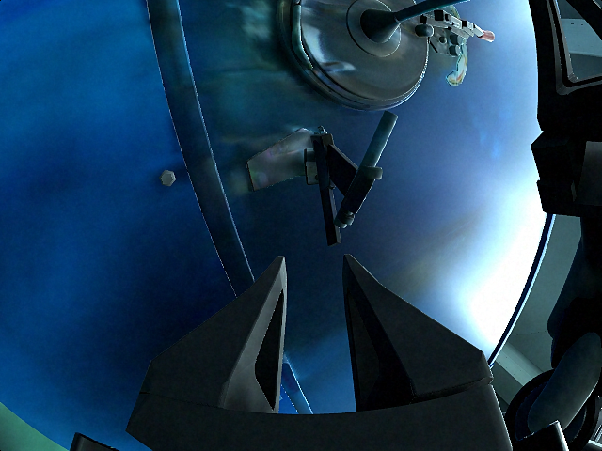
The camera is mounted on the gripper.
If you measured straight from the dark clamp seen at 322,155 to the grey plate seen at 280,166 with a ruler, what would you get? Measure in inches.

I'd say 1.7 inches.

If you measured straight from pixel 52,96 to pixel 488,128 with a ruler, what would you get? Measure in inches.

I'd say 17.5 inches.

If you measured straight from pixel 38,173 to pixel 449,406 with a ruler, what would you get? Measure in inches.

I'd say 8.8 inches.

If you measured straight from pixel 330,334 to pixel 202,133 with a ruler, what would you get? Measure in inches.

I'd say 10.2 inches.

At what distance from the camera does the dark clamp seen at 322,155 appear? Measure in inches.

I'd say 6.2 inches.

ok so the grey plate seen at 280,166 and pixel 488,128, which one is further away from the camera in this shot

Pixel 488,128 is further.

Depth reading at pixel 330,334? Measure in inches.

It's about 11.5 inches away.

